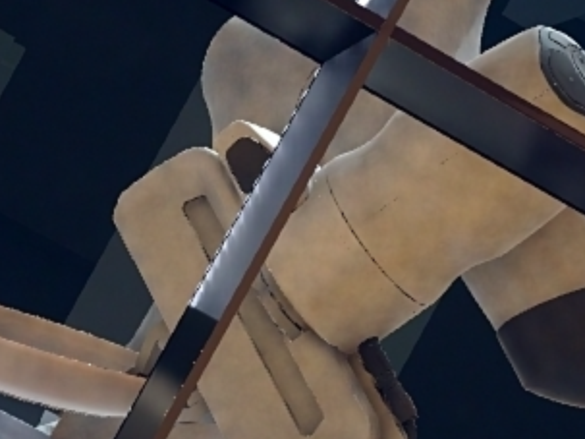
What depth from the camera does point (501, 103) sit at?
0.389m

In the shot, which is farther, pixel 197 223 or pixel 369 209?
pixel 197 223

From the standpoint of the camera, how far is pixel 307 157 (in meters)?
0.381

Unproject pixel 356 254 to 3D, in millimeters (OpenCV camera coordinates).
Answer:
(30, 16, 689)

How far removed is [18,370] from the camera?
0.727 metres

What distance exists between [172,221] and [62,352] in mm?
180

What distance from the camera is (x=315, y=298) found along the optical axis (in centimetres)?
69.8

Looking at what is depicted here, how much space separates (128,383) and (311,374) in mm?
102

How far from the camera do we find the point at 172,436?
3.364ft

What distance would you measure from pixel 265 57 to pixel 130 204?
32.1 cm

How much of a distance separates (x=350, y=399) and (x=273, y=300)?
62 millimetres

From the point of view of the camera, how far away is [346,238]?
0.690 m

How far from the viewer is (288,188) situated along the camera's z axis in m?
0.386

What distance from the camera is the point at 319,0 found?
1.269 feet

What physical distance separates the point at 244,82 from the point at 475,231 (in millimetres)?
426

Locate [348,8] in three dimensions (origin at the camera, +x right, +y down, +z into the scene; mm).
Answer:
(15, -54, 378)

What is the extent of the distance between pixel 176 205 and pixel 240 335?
81 mm

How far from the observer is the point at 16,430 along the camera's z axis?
102.8 cm

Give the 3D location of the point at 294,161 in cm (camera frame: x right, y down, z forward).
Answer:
(0.1, -1.6, 41.1)
